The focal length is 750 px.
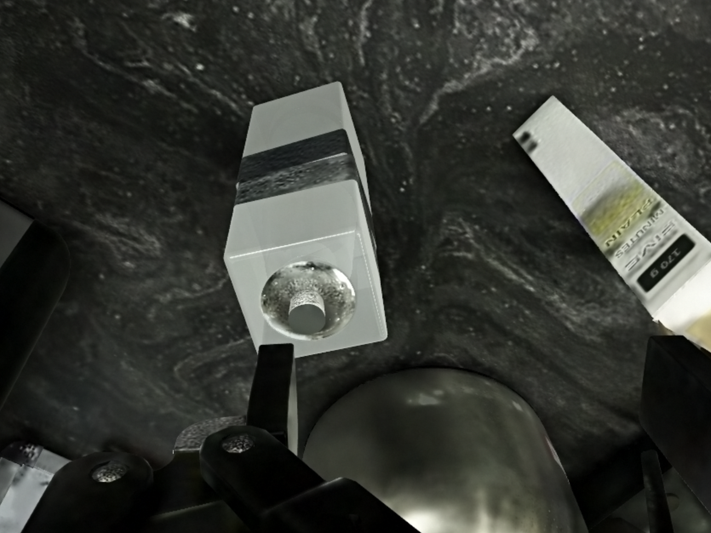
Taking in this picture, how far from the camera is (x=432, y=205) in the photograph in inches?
15.67

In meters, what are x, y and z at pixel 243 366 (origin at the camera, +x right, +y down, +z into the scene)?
(-0.067, 0.060, 0.447)

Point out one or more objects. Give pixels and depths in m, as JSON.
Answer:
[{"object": "gray rectangular container", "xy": [291, 196], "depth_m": 0.261}]

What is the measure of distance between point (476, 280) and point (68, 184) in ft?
0.74

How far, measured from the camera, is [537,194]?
39.8 cm

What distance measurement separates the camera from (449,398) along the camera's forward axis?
0.42m

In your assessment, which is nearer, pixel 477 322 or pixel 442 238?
pixel 442 238

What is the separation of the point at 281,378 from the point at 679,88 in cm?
30.9

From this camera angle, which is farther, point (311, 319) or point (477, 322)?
point (477, 322)

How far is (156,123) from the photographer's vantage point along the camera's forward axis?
1.205 feet

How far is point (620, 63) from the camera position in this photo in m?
0.36

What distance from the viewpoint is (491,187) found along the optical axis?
39.4cm

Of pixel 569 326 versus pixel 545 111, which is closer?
pixel 545 111

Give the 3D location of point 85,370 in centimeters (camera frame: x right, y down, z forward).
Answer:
(-16.3, 6.3, 44.4)

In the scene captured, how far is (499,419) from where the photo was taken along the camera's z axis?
1.368ft

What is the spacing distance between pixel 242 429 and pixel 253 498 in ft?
0.06

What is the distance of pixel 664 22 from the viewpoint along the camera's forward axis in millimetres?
355
